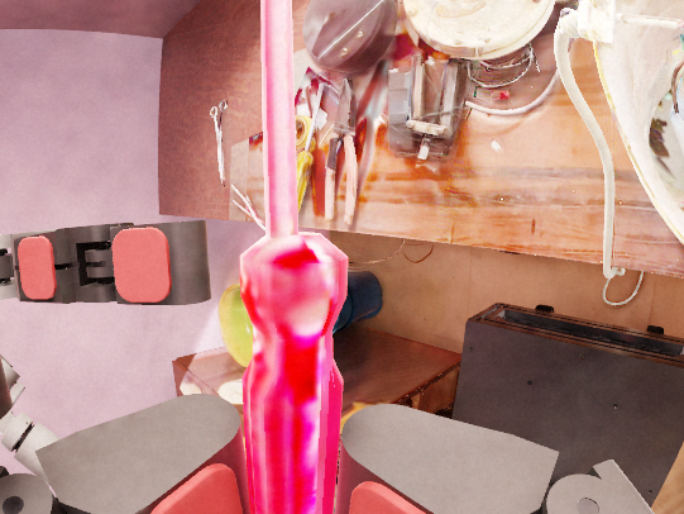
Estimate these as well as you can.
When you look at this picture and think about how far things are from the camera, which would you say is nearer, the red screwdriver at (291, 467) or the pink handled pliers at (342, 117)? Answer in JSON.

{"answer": "red screwdriver"}

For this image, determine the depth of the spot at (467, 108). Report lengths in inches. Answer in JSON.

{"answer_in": 14.9}

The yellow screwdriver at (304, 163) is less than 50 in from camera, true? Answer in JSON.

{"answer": true}

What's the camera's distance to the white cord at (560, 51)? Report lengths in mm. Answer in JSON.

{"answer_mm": 149}

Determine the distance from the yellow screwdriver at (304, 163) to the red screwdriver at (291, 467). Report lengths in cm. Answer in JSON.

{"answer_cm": 50.0}

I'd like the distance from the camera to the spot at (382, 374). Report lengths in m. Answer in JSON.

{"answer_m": 1.077}

